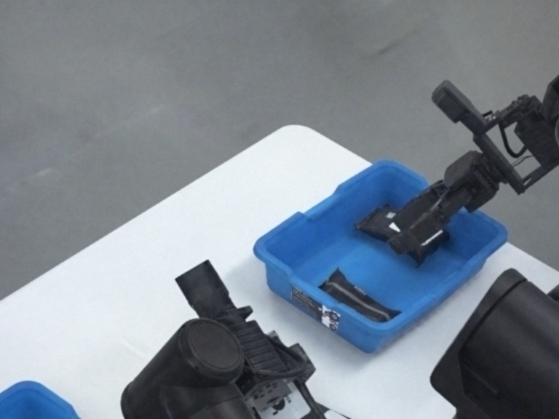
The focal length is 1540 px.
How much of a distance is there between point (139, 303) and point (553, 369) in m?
0.962

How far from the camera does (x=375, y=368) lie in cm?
206.2

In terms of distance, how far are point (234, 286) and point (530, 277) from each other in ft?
1.445

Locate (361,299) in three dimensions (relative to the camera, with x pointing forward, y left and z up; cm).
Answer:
(211.8, -11.3, -12.4)

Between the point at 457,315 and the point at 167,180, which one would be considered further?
the point at 167,180

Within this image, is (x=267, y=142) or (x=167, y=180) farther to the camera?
(x=167, y=180)

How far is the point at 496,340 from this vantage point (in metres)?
1.255

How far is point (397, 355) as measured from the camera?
6.845 ft

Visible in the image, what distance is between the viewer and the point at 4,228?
3351 mm

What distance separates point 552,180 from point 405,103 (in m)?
0.436

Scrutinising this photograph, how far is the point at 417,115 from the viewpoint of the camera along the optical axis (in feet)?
12.756

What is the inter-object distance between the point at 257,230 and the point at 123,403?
0.741 metres

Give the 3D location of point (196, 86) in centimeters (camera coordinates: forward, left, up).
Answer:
(386.9, 20.8, 31.1)

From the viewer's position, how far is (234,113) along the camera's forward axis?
3795 millimetres

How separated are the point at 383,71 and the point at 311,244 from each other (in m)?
1.877

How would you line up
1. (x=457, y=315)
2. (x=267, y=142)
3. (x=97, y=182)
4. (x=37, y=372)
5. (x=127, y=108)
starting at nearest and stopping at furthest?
(x=37, y=372), (x=457, y=315), (x=267, y=142), (x=97, y=182), (x=127, y=108)

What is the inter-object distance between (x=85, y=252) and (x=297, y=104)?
5.733ft

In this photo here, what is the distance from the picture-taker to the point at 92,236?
3366 millimetres

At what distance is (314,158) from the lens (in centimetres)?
241.3

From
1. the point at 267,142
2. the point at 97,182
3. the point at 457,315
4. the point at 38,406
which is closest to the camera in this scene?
the point at 38,406

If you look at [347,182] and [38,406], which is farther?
[347,182]

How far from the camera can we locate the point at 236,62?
3974mm

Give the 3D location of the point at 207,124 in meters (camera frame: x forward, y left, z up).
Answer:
(3.746, 0.177, 0.207)
